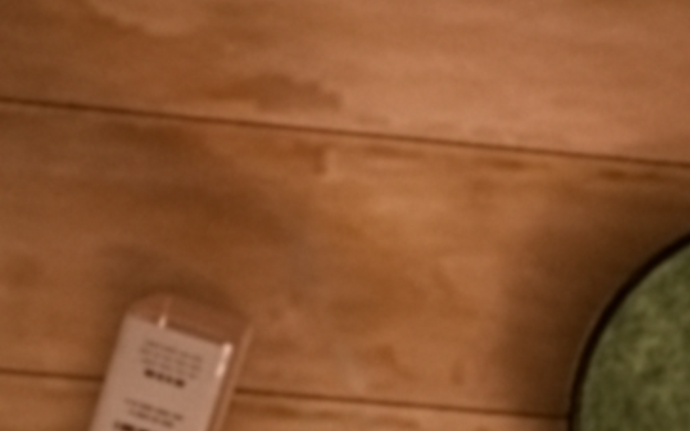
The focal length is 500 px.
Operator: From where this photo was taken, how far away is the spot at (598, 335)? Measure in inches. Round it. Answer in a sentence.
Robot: It's about 9 inches away.
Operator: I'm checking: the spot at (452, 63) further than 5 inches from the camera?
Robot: Yes.
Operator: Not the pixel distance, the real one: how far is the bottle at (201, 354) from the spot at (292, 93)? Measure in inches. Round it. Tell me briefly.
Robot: approx 6 inches
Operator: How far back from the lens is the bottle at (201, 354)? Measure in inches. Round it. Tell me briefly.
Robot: Around 9 inches.
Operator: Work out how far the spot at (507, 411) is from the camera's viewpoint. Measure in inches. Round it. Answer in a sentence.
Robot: It's 11 inches away.
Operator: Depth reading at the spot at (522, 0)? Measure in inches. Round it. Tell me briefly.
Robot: Around 12 inches.
